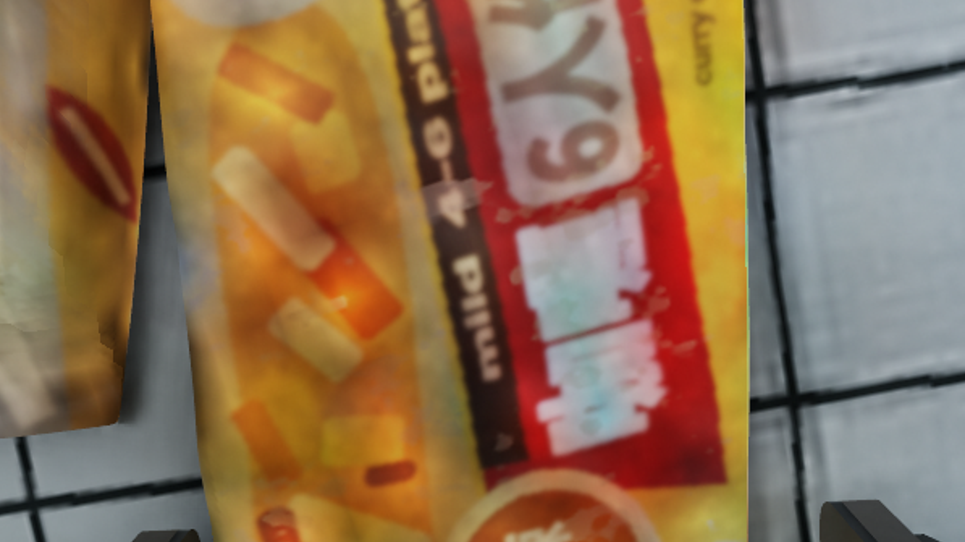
how much further forward from fingertips to point (x=809, y=178)
0.011m

how much further forward from fingertips to point (x=957, y=411)
0.011m

how much further forward from fingertips to point (x=55, y=465)
0.008m

